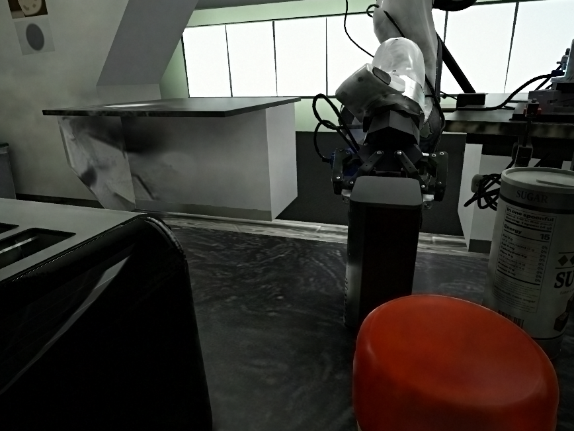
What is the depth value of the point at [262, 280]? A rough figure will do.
21 inches
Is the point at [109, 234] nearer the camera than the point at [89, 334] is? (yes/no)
No
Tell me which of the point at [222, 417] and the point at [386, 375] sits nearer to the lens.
The point at [386, 375]
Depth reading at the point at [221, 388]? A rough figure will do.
14 inches
